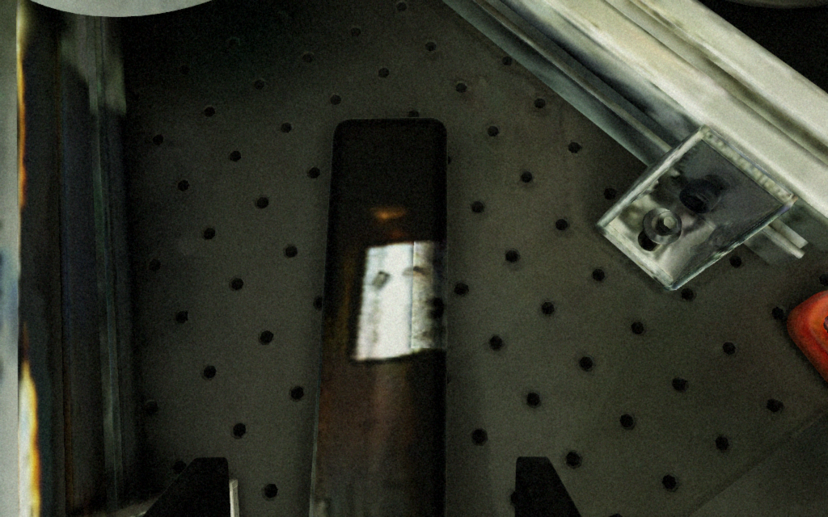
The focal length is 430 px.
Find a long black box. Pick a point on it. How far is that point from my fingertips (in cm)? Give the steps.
Where the fingertips would meet: pixel (376, 479), depth ≈ 10.4 cm
Long black box: pixel (389, 396), depth ≈ 14.0 cm
Ahead = object depth - fingertip depth = 14.0 - 10.4 = 3.6 cm
Right of the fingertips ≈ 0.1 cm
Down from the fingertips ≈ -0.9 cm
Total distance = √(ahead² + right² + down²) = √(3.6² + 0.1² + (-0.9)²) = 3.7 cm
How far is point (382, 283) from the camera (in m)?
0.148
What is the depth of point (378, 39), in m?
0.200
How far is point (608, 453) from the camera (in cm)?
16.2
